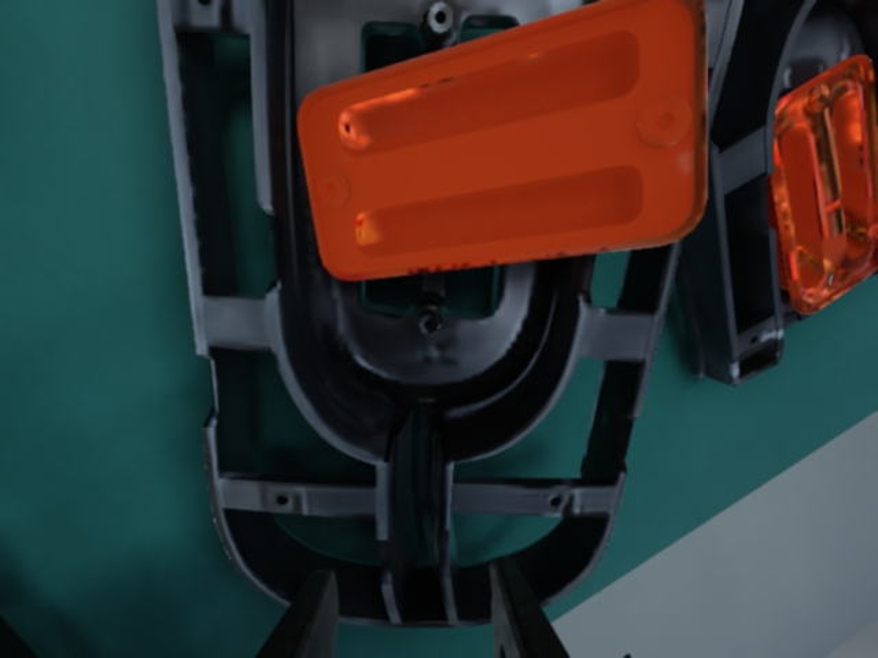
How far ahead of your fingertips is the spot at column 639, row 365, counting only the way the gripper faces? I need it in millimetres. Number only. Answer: 9
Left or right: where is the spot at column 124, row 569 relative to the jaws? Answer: left
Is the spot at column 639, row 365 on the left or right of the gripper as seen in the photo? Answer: right
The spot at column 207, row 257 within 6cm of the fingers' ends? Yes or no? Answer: No.
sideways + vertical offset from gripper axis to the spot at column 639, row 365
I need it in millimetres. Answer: right by 49, up by 52
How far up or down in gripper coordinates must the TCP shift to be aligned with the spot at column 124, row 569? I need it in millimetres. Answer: down by 13
